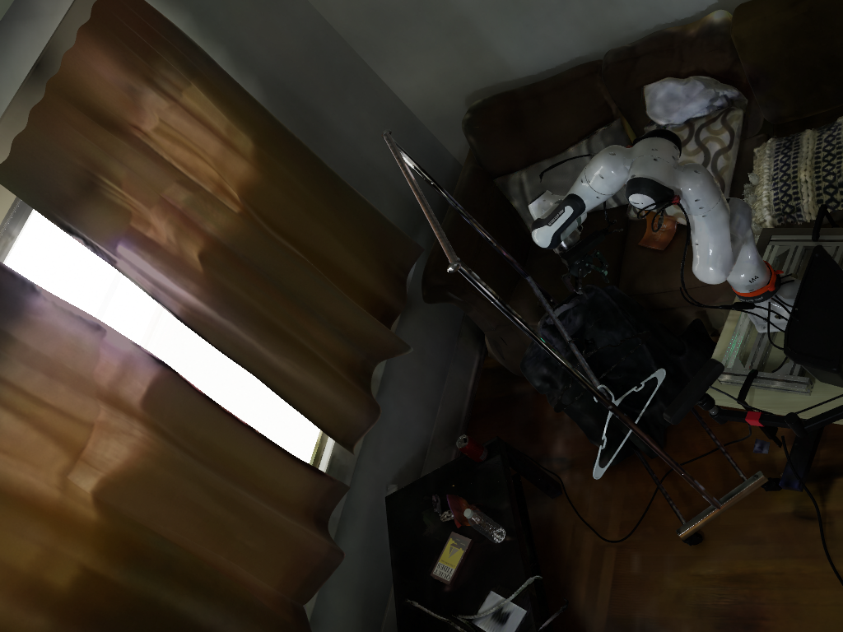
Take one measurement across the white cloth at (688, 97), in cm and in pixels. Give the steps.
Real span ≈ 35.6 cm
Edge pixels: (643, 106), (737, 89)
Apparent span = sqrt((737 - 643)^2 + (106 - 89)^2) = 96 px
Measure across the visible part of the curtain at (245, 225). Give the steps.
Real span ≈ 164.4 cm
Edge pixels: (52, 76), (410, 352)
Apparent span = sqrt((410 - 52)^2 + (352 - 76)^2) = 452 px
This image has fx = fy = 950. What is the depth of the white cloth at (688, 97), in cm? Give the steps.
Depth = focal length * real span / apparent span = 950 * 35.6 / 96 = 352.3 cm
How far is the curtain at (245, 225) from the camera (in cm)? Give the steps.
Depth = focal length * real span / apparent span = 950 * 164.4 / 452 = 345.5 cm
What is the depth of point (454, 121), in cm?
453.2
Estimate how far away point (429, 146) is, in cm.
460.9
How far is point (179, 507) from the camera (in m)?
2.979
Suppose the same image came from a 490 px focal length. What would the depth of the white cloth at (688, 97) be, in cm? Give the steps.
Depth = focal length * real span / apparent span = 490 * 35.6 / 96 = 181.7 cm
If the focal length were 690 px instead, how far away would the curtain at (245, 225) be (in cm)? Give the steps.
Depth = focal length * real span / apparent span = 690 * 164.4 / 452 = 251.0 cm
